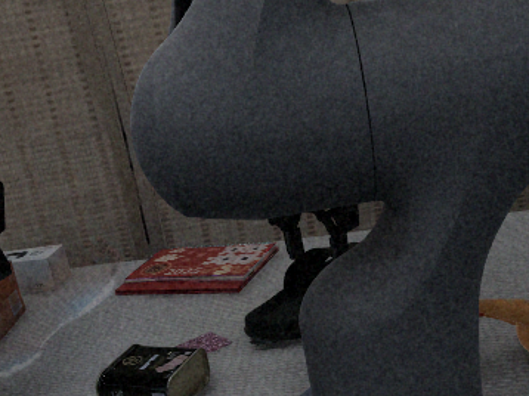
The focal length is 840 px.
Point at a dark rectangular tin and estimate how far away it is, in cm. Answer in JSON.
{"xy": [166, 380], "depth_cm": 90.3}
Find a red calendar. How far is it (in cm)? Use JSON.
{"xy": [229, 268], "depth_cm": 130.8}
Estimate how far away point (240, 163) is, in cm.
43.4
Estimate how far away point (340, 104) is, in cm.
42.4
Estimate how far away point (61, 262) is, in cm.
142.3
